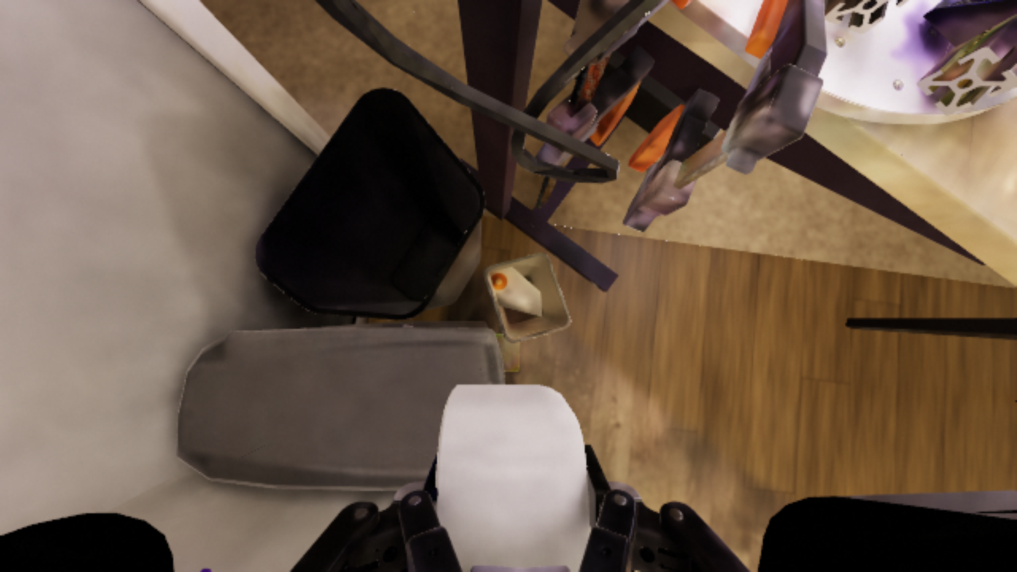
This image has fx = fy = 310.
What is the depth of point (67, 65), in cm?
29.8
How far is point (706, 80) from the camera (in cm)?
21.8
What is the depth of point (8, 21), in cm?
26.1
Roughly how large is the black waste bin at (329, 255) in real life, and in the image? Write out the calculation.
Real span ≈ 36.4 cm
Opposite edges: (325, 314), (446, 144)
Span in pixels = √((446 - 325)² + (314 - 144)²) = 209 px
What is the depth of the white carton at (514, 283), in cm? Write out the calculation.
Real span ≈ 12.4 cm
Opposite edges: (510, 267), (522, 311)
Span in pixels = √((522 - 510)² + (311 - 267)²) = 46 px
Depth = focal length · real span / span in pixels = 310 · 12.4 / 46 = 83.6 cm
